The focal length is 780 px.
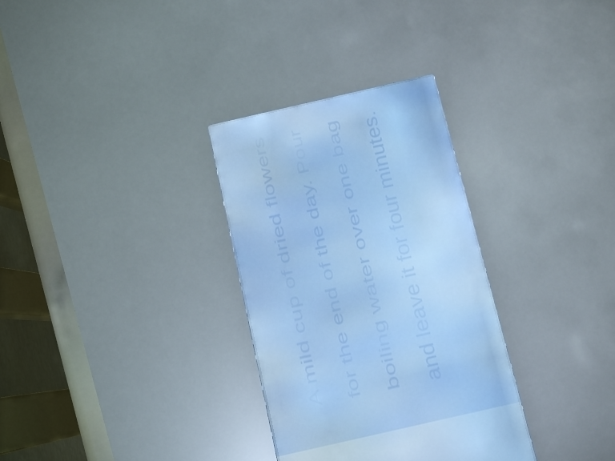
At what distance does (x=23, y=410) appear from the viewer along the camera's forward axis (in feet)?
1.155

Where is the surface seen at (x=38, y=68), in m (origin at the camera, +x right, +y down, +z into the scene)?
(-0.109, -0.066, 0.319)

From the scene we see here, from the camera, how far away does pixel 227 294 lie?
299mm

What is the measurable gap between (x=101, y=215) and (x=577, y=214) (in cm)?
18.4

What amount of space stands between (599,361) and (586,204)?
59mm

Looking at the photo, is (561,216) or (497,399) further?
(561,216)

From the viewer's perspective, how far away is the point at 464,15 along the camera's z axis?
31.4cm

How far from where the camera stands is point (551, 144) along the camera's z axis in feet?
0.996

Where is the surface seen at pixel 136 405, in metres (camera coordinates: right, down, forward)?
(-0.064, 0.066, 0.294)

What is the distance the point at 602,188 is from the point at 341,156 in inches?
5.05

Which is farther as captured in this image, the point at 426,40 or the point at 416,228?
the point at 426,40

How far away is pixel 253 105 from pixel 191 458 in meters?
0.138

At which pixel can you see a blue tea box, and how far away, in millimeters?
(387, 322), 215 millimeters

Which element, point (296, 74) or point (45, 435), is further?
point (45, 435)

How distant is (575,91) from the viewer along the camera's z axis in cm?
30.7

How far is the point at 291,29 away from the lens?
1.040 ft

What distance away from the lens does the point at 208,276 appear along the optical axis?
0.987 feet

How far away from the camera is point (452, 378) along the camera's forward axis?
211 mm
